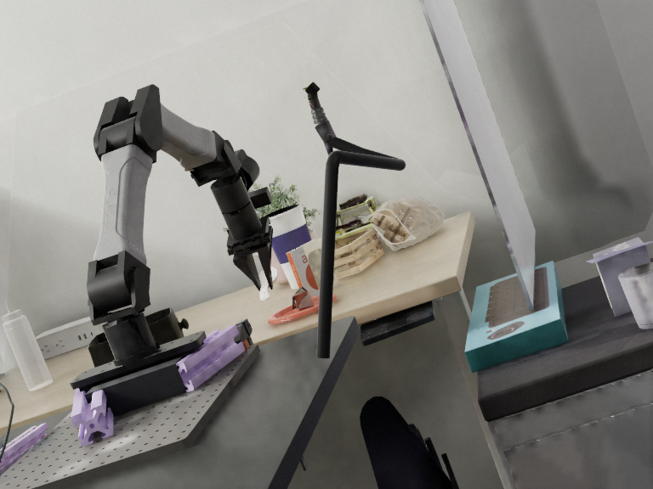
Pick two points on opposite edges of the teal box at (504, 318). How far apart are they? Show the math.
True size ≈ 17.4 cm
Endpoints: (467, 331), (562, 300)
Apparent size = √((562 - 467)² + (331 - 300)²) = 100 px
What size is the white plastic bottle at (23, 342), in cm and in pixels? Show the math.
True size ≈ 15.0 cm
Endpoints: (13, 318), (41, 387)
Apparent size = √((41 - 13)² + (387 - 318)²) = 74 px
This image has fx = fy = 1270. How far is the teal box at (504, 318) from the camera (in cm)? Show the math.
Distance from the camera = focal length · true size / apparent size = 1270 · 17.4 / 100 = 221.0 cm
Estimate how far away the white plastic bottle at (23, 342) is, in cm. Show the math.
Distance from the camera = focal length · true size / apparent size = 1270 · 15.0 / 74 = 257.4 cm
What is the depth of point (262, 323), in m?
2.35
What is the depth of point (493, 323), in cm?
212.3
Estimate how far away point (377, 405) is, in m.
1.91
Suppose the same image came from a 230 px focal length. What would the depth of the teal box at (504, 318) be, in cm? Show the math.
Distance from the camera = focal length · true size / apparent size = 230 · 17.4 / 100 = 40.0 cm
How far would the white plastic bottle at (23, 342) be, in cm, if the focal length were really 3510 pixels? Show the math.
Distance from the camera = focal length · true size / apparent size = 3510 · 15.0 / 74 = 711.5 cm
